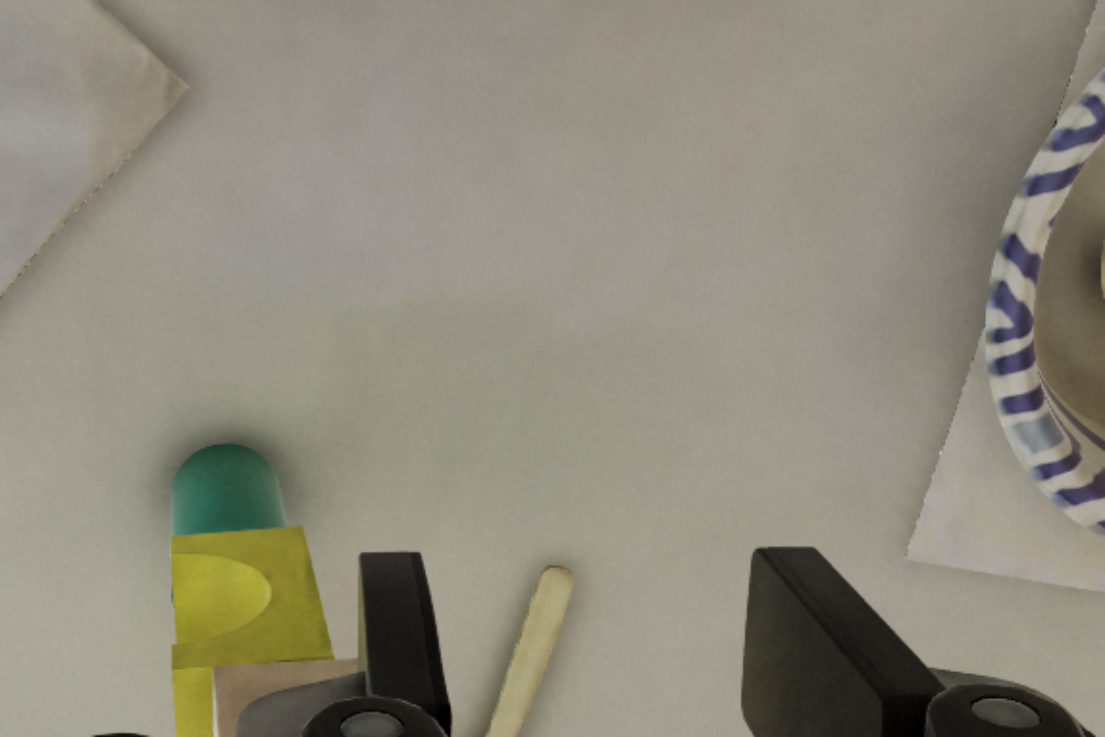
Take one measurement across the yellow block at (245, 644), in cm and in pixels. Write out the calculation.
Physical span ≈ 2.9 cm
Edges: (171, 651), (328, 638)
Span in pixels = √((328 − 171)² + (651 − 638)²) = 158 px
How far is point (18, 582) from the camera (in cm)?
37.7
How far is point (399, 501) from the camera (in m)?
0.385
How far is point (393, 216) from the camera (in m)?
0.363
